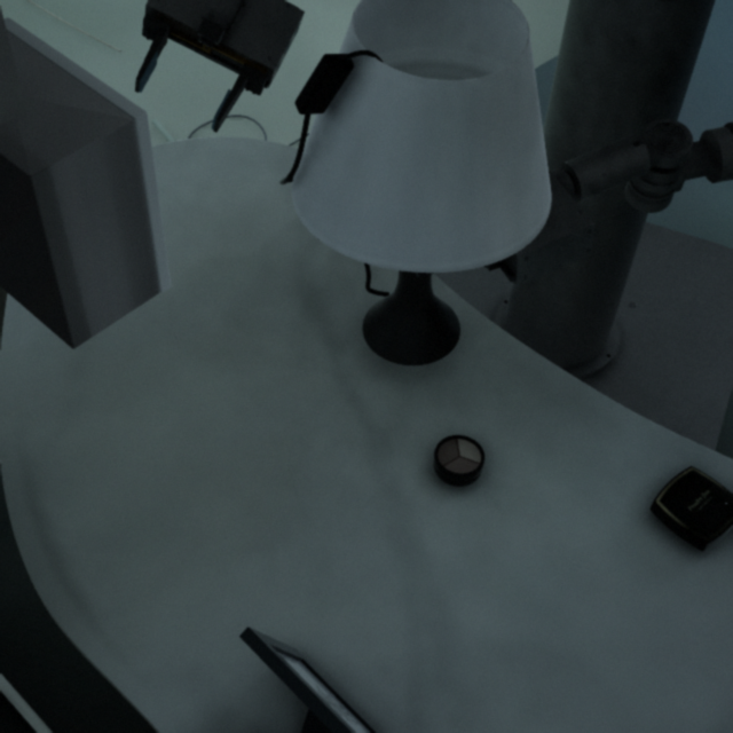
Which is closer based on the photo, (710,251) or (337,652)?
(337,652)

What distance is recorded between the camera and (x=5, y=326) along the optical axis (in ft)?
3.826

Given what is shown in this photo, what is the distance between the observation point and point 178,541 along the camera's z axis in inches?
39.58

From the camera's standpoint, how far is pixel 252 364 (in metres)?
1.146

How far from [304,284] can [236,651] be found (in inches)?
17.54

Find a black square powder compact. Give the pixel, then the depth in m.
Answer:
(690,504), 1.027 m

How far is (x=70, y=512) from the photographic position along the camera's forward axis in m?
1.021

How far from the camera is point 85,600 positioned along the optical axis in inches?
37.90

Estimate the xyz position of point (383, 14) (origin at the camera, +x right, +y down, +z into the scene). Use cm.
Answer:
(1.4, -29.9, 92.4)

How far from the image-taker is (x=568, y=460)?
1082 mm

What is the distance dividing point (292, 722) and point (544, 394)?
433 millimetres

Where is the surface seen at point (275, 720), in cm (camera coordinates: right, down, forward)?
(-7.5, 29.3, 89.9)

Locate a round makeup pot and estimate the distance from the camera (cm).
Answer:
(465, 452), 106.0 cm

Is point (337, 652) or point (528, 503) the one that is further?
point (528, 503)

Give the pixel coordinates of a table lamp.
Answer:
(395, 155)

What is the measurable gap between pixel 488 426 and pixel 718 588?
0.878 ft

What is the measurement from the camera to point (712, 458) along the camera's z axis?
1.091 m

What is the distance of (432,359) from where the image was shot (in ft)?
3.646

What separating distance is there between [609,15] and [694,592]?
24.04 inches

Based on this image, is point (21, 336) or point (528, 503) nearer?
point (528, 503)
